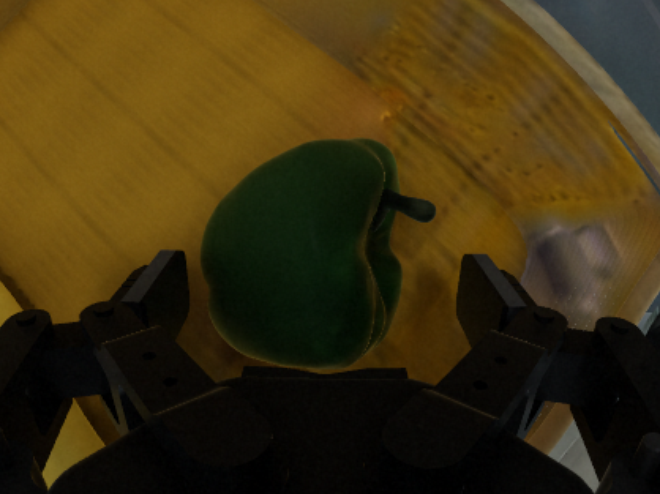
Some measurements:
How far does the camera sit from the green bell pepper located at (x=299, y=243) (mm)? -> 122
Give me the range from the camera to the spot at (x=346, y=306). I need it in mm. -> 120
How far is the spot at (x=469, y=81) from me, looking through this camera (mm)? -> 170
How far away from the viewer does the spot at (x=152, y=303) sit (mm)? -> 115
